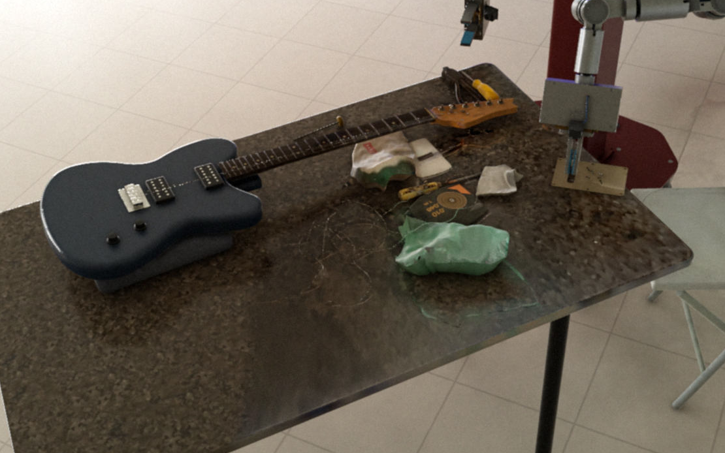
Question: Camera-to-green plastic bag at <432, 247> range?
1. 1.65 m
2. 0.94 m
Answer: 1

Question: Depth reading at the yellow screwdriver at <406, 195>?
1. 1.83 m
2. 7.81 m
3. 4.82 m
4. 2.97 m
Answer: 1

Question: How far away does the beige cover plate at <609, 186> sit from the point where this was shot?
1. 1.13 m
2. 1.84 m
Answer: 2

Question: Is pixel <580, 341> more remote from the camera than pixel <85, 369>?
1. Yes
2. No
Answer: 1

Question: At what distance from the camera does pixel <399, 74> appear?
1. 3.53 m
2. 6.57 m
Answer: 1

